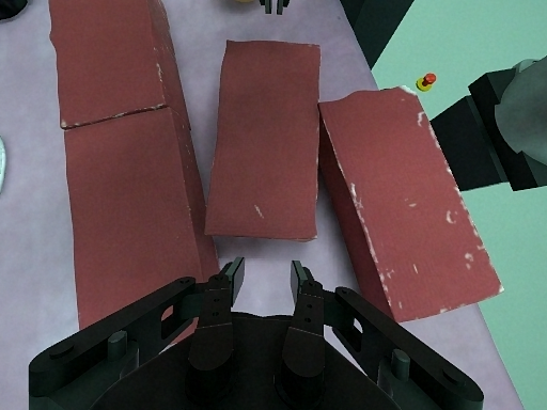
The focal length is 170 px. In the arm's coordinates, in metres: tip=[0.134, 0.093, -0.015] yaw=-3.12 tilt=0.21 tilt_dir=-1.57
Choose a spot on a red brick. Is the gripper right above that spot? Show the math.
Red brick: pixel (259, 104)
Going straight down, the gripper lands at: (268, 259)
Gap right in the picture: about -0.022 m
Gap up in the picture: about 0.179 m
Picture right, in the arm's axes = (cos(yaw), sin(yaw)) = (cos(-3.12), sin(-3.12)) = (-1.000, -0.022)
Picture up, in the arm's axes = (-sin(yaw), cos(yaw)) = (0.022, -1.000)
Move = gap right * picture right + gap up * picture up = -0.022 * (-1.000, -0.022) + 0.179 * (0.022, -1.000) = (0.026, -0.179) m
New position = tip + move = (0.134, 0.093) + (0.026, -0.179) = (0.160, -0.086) m
Length of the move = sqrt(0.026^2 + (-0.179)^2) = 0.181 m
Lined up (within 0.02 m)? 0.181 >= 0.02, so no
